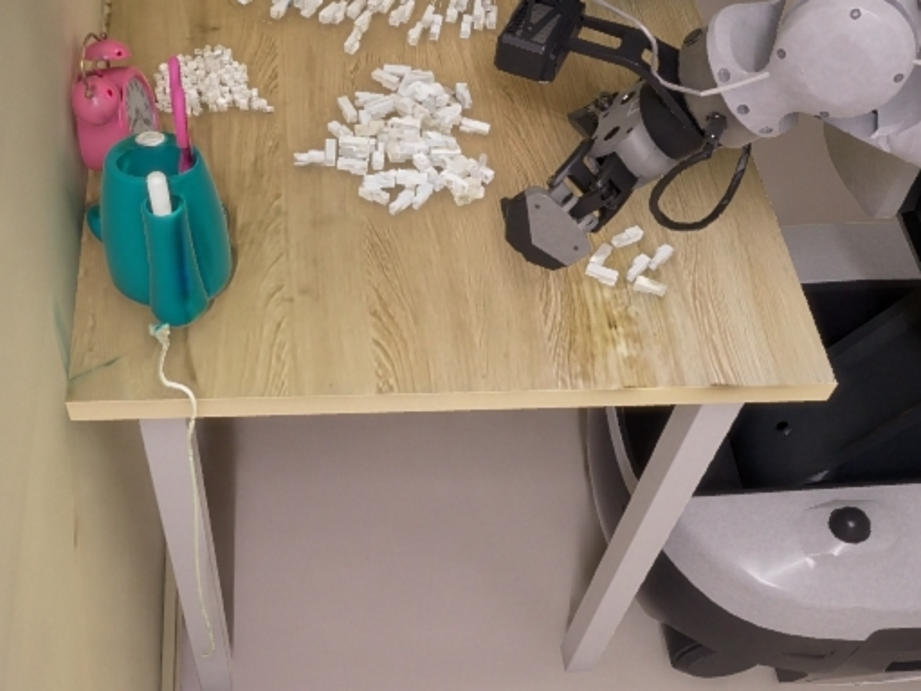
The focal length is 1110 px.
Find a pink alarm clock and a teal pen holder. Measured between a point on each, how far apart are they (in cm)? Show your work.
Pink alarm clock: at (96, 100), depth ≈ 86.0 cm
Teal pen holder: at (155, 276), depth ≈ 82.7 cm
Offset across the image ≈ 15.2 cm
Depth offset = 86.0 − 82.7 = 3.3 cm
Straight-line distance = √(offset across the image² + depth offset²) = √(15.2² + 3.3²) = 15.6 cm
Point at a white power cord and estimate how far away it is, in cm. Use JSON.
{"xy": [157, 331], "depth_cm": 84.6}
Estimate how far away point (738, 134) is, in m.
0.665
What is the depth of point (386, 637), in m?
1.518
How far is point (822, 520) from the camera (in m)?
1.266
